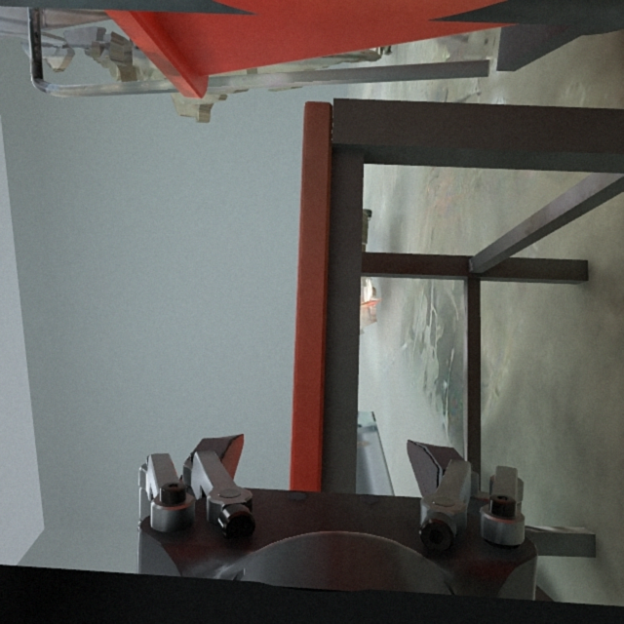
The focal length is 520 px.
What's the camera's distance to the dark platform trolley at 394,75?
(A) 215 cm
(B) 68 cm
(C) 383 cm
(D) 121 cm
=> B
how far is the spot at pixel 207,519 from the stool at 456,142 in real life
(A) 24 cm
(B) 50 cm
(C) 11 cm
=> A
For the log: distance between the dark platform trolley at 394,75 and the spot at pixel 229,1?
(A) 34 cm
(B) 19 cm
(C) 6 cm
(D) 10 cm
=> A
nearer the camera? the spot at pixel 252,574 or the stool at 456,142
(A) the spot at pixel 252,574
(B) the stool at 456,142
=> A
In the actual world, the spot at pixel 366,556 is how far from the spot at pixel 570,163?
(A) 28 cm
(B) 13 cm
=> A
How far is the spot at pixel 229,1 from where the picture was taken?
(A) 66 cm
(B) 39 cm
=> B
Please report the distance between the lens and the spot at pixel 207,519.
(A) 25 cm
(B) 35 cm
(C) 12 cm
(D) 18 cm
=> C
